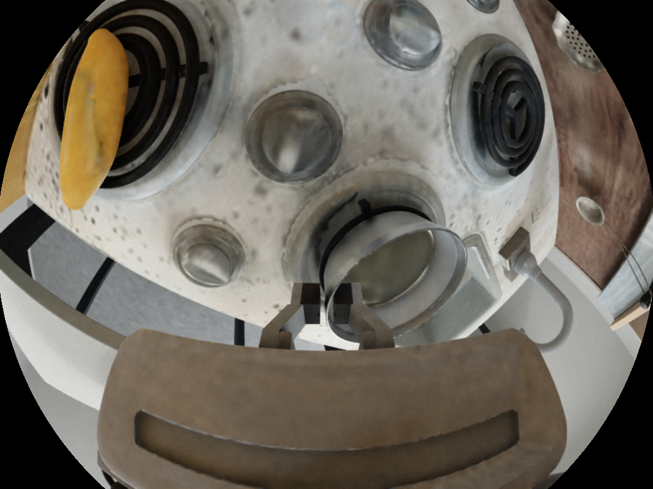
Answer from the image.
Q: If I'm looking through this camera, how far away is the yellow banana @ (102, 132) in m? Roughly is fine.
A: About 0.05 meters.
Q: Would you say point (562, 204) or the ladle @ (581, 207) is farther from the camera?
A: Point (562, 204).
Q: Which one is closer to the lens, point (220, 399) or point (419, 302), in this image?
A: Point (220, 399).
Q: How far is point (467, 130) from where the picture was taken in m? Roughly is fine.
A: About 0.12 meters.
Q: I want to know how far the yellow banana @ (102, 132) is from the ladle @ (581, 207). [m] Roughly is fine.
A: About 0.42 meters.
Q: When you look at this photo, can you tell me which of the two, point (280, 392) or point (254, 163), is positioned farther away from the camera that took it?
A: Point (254, 163).
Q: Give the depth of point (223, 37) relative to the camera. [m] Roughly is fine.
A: About 0.06 meters.
